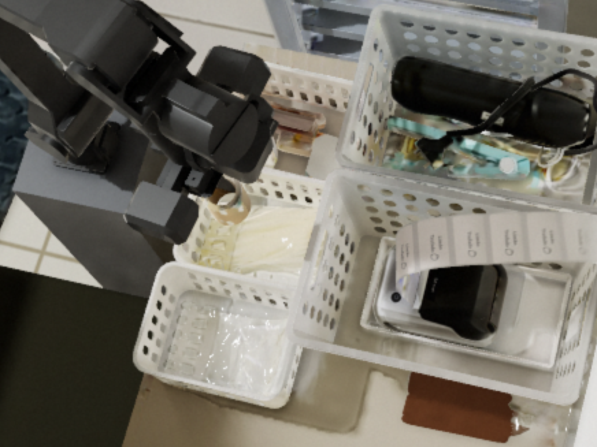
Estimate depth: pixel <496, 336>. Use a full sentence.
Pixel <496, 336> sits 1.54 m from the camera.
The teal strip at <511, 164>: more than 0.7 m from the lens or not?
Yes
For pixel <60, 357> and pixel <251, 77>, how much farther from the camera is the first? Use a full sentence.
The front-to-back separation from pixel <251, 77> back to pixel <60, 357> is 0.58 m.
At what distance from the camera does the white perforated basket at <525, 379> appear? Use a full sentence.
The white perforated basket at <525, 379> sits 1.52 m from the camera.
